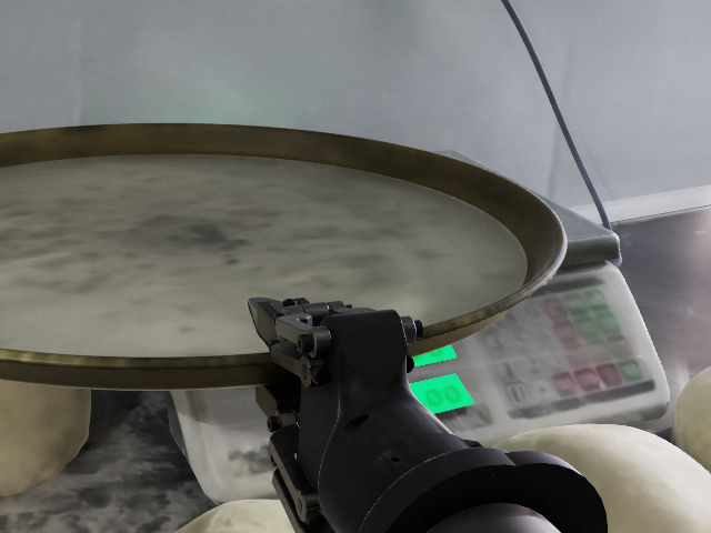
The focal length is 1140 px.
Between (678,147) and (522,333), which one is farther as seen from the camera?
(678,147)

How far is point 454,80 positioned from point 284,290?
571 millimetres

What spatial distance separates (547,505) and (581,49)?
890 mm

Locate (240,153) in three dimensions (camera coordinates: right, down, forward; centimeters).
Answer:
(-8.1, -8.0, 80.8)

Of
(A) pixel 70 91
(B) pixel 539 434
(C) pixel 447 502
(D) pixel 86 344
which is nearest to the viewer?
(C) pixel 447 502

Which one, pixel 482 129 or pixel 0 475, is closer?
pixel 0 475

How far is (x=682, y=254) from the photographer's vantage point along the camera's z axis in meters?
1.108

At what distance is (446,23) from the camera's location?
3.446 ft

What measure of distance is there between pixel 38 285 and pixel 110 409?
235mm

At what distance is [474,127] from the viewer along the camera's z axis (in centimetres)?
111.2

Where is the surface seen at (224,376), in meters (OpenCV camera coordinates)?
(-0.051, 0.043, 0.443)

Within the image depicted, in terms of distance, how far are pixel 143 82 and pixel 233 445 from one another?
1.234 ft

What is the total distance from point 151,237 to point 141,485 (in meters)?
0.159

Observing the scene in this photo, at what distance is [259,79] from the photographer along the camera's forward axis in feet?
3.175

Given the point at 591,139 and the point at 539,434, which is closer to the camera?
the point at 539,434

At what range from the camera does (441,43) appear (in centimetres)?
105.6

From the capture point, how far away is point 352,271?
0.585 metres

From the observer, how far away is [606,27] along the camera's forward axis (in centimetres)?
115.7

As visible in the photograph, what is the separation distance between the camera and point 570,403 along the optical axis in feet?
2.447

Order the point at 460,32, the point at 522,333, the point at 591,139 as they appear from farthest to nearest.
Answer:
the point at 591,139 → the point at 460,32 → the point at 522,333

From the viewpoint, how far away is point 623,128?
122.2 cm

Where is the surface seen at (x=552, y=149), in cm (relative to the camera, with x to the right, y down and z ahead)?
(20.3, -12.1, 117.8)

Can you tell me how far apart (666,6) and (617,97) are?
0.106m
